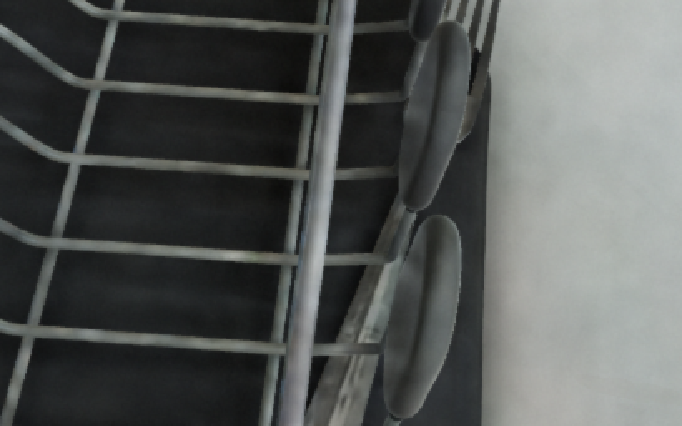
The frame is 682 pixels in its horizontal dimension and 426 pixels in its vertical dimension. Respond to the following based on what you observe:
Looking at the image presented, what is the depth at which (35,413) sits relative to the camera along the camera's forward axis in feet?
1.155

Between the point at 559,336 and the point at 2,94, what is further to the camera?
the point at 2,94

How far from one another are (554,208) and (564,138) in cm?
3.2

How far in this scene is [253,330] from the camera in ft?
1.198

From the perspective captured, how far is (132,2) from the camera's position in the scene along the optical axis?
436 mm

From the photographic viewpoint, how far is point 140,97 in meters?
0.413

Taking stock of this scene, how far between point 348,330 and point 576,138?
0.427 ft

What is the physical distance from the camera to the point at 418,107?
11.61 inches

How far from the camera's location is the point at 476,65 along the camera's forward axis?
0.418 metres

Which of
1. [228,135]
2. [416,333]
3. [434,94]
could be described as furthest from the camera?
[228,135]

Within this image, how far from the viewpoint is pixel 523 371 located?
1.240 ft

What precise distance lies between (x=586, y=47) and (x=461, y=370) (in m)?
0.161

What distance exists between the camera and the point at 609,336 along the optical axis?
0.384m

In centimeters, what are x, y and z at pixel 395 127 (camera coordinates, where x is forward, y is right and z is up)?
(40.6, 2.0, 3.1)

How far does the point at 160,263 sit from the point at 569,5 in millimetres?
205

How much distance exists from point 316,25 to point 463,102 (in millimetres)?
129

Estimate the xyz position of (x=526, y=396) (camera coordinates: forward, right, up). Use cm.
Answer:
(37.3, 6.2, -6.2)

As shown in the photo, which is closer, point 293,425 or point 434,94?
point 293,425

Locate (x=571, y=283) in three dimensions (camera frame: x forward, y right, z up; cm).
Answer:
(39.4, 8.2, -2.5)

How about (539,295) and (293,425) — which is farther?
(539,295)

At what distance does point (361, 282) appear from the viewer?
1.196 feet

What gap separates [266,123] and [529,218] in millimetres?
103

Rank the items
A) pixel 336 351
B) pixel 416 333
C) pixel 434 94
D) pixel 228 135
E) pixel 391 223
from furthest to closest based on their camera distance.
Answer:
pixel 228 135 → pixel 391 223 → pixel 336 351 → pixel 434 94 → pixel 416 333
